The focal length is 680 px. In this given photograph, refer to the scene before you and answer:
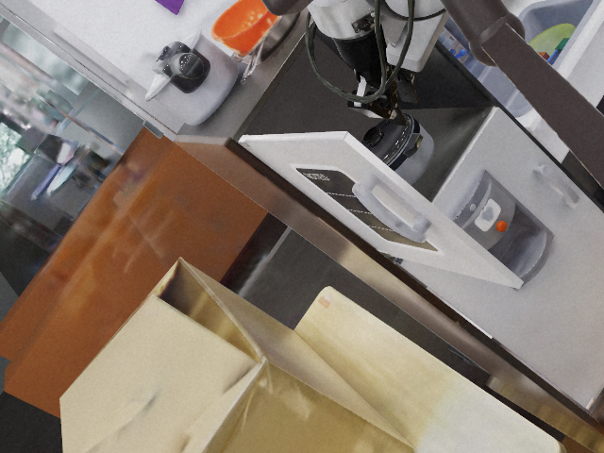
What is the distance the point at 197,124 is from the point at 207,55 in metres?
0.104

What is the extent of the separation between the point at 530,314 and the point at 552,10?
1.740 ft

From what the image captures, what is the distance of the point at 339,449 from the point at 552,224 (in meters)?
0.487

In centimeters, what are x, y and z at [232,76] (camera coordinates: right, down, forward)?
(-10.1, -21.8, 98.9)

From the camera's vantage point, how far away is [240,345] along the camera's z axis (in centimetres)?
101.6

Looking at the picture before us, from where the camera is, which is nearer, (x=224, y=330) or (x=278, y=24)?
(x=278, y=24)

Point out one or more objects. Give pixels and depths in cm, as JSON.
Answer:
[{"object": "silver metal pan", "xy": [264, 53], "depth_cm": 92.3}, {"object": "grey pot", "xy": [421, 157], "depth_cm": 102.9}, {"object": "white door", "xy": [391, 220], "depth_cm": 67.2}]

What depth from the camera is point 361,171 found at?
674 mm

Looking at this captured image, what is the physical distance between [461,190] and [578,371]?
422mm

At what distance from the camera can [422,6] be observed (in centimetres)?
55.5

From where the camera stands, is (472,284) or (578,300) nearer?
(472,284)

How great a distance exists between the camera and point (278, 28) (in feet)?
2.971

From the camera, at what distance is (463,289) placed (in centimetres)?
103.7

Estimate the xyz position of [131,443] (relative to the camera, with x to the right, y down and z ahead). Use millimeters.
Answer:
(-276, 351, 1099)

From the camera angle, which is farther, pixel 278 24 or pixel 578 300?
pixel 578 300

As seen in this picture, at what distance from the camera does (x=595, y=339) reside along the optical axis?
45.99 inches

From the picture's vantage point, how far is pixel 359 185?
658 mm

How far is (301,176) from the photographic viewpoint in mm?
834
